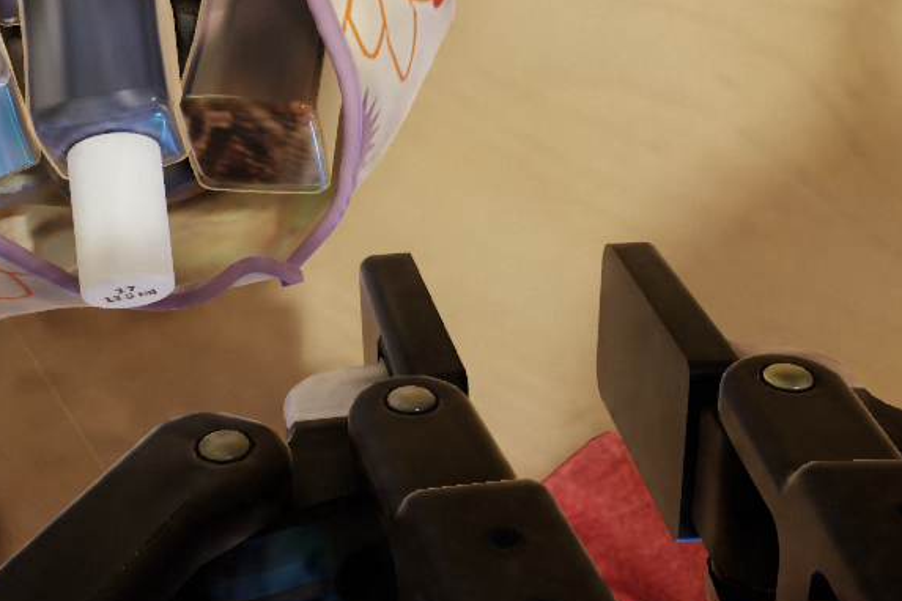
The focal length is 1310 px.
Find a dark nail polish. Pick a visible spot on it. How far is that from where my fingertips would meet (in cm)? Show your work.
Where the fingertips would meet: pixel (507, 316), depth ≈ 17.4 cm
Dark nail polish: pixel (123, 81), depth ≈ 23.5 cm
Ahead = object depth - fingertip depth = 23.5 - 17.4 = 6.1 cm
Right of the fingertips ≈ -6.0 cm
Down from the fingertips ≈ -3.5 cm
Distance = √(ahead² + right² + down²) = √(6.1² + (-6.0)² + (-3.5)²) = 9.2 cm
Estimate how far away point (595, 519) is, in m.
0.35
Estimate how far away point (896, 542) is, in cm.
9.5
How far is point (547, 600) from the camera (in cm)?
9.0
